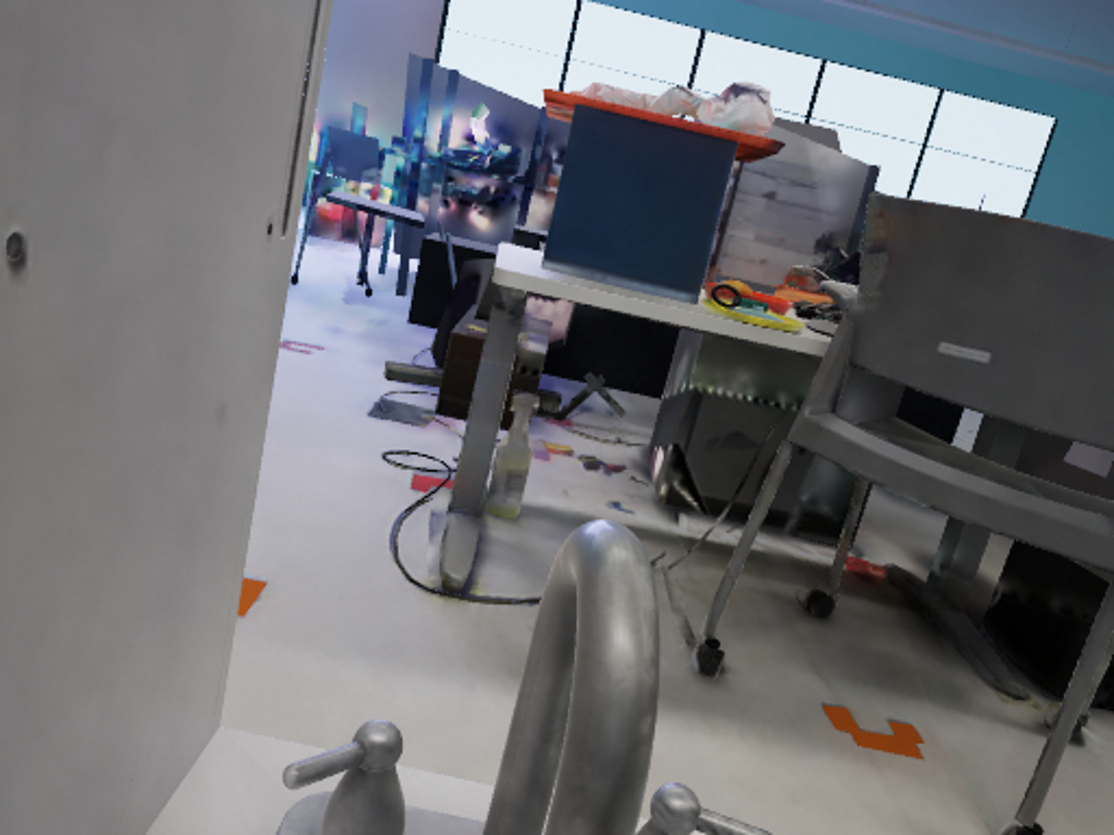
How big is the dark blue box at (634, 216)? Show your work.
Physical span ≈ 26.8 cm
Endpoints: (617, 287), (657, 122)
Apparent span = √((657 - 617)² + (287 - 122)²) = 170 px
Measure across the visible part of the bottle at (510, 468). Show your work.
Physical span ≈ 28.2 cm
Endpoints: (501, 517), (526, 392)
Apparent span = √((526 - 501)² + (517 - 392)²) = 127 px
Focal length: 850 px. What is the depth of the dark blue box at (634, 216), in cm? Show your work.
Depth = focal length · physical span / apparent span = 850 · 26.8 / 170 = 134.0 cm
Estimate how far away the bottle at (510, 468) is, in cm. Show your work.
Depth = focal length · physical span / apparent span = 850 · 28.2 / 127 = 188.7 cm
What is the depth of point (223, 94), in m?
0.22
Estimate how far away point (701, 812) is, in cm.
27.7
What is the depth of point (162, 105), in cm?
19.2
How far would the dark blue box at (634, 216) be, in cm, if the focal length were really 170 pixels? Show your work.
Depth = focal length · physical span / apparent span = 170 · 26.8 / 170 = 26.8 cm
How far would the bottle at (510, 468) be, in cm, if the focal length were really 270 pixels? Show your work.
Depth = focal length · physical span / apparent span = 270 · 28.2 / 127 = 60.0 cm
